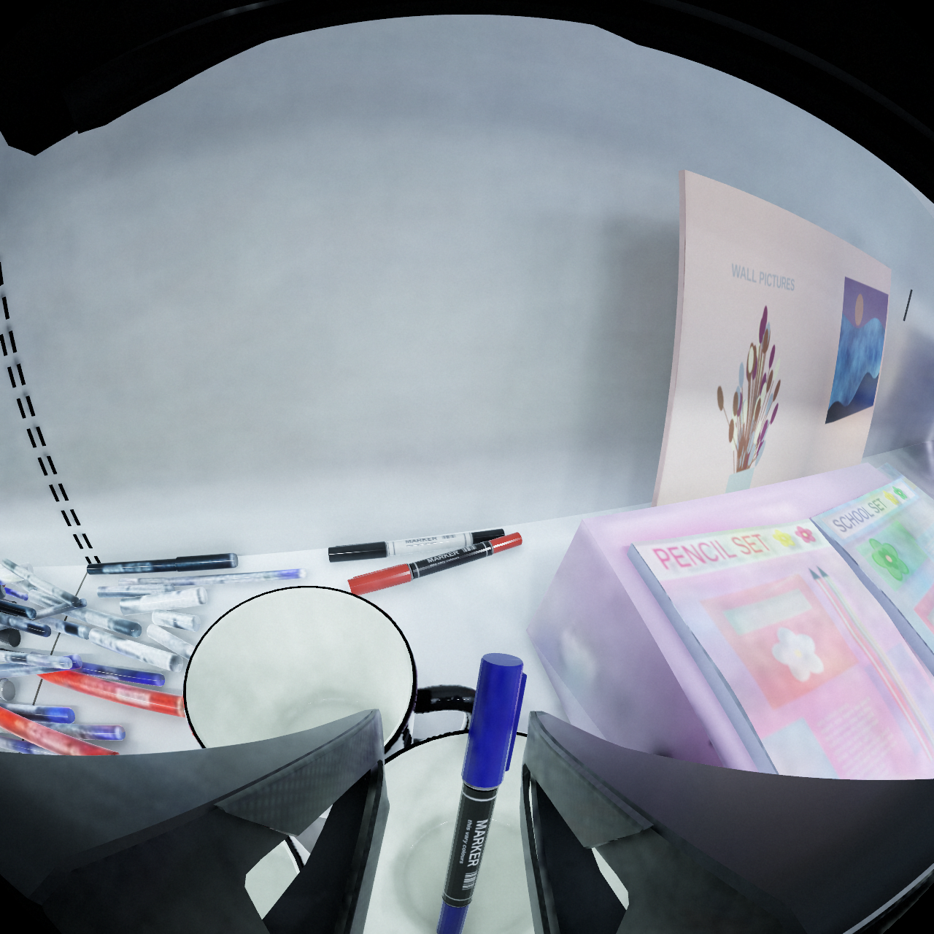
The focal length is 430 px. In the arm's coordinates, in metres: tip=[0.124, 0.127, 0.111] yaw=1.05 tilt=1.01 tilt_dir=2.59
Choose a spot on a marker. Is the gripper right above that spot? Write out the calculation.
Marker: at (480, 813)
Spot straight below the gripper: (446, 838)
Error right in the picture ≈ 0.010 m
Error up in the picture ≈ -0.002 m
Picture right, in the arm's axes = (cos(yaw), sin(yaw)) = (cos(1.05), sin(1.05)) = (0.498, 0.867)
Picture up, in the arm's axes = (-sin(yaw), cos(yaw)) = (-0.867, 0.498)
Move = error right × picture right + error up × picture up = 0.010 × (0.498, 0.867) + (-0.002) × (-0.867, 0.498) = (0.007, 0.008) m
New position = tip + move = (0.124, 0.127) + (0.007, 0.008) = (0.131, 0.135) m
Length of the move = √(0.007² + 0.008²) = 0.011 m
Lined up (within 0.02 m)? 0.011 < 0.02, so yes
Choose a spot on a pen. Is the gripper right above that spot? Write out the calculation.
Pen: at (103, 621)
Spot straight below the gripper: (446, 838)
Error right in the picture ≈ -0.250 m
Error up in the picture ≈ 0.093 m
Picture right, in the arm's axes = (cos(yaw), sin(yaw)) = (cos(1.05), sin(1.05)) = (0.498, 0.867)
Picture up, in the arm's axes = (-sin(yaw), cos(yaw)) = (-0.867, 0.498)
Move = error right × picture right + error up × picture up = -0.250 × (0.498, 0.867) + 0.093 × (-0.867, 0.498) = (-0.205, -0.170) m
New position = tip + move = (0.124, 0.127) + (-0.205, -0.170) = (-0.081, -0.043) m
Length of the move = √((-0.205)² + (-0.170)²) = 0.266 m
Lined up (within 0.02 m)? 0.266 ≥ 0.02, so no
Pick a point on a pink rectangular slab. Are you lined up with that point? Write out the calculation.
Pink rectangular slab: at (776, 338)
Spot straight below the gripper: (446, 838)
Error right in the picture ≈ 0.232 m
Error up in the picture ≈ 0.229 m
Picture right, in the arm's axes = (cos(yaw), sin(yaw)) = (cos(1.05), sin(1.05)) = (0.498, 0.867)
Picture up, in the arm's axes = (-sin(yaw), cos(yaw)) = (-0.867, 0.498)
Move = error right × picture right + error up × picture up = 0.232 × (0.498, 0.867) + 0.229 × (-0.867, 0.498) = (-0.083, 0.315) m
New position = tip + move = (0.124, 0.127) + (-0.083, 0.315) = (0.041, 0.442) m
Length of the move = √((-0.083)² + 0.315²) = 0.326 m
Lined up (within 0.02 m)? 0.326 ≥ 0.02, so no
